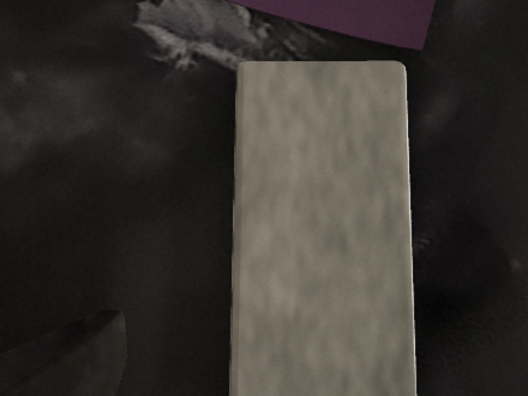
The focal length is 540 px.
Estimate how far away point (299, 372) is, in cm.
14.9
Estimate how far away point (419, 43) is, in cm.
17.4
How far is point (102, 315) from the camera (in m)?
0.099
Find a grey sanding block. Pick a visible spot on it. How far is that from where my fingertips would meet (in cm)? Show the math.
Where the fingertips would meet: pixel (348, 336), depth ≈ 10.5 cm
Grey sanding block: pixel (319, 232), depth ≈ 15.5 cm
Forward = object depth - fingertip depth = 15.5 - 10.5 = 5.0 cm
Right of the fingertips ≈ -0.2 cm
Down from the fingertips ≈ -1.5 cm
Total distance = sqrt(forward^2 + right^2 + down^2) = sqrt(5.0^2 + (-0.2)^2 + (-1.5)^2) = 5.2 cm
